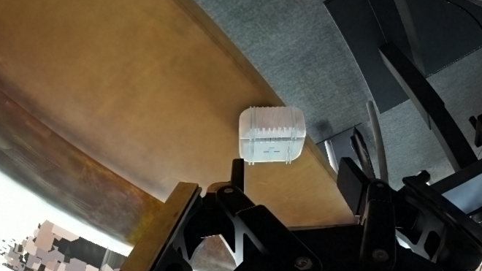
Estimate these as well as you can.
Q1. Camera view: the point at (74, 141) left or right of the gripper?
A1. Left, judging by the image.

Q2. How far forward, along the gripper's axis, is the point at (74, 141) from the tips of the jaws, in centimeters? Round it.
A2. 5 cm along the approach axis.

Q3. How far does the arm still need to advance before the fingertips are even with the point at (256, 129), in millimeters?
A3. About 16 mm, forward only.

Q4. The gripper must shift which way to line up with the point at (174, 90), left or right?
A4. Pretty sure it's left.

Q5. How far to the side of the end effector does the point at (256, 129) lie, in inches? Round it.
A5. It's 1 in to the left.

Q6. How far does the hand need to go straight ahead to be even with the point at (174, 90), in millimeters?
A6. Estimated 25 mm.

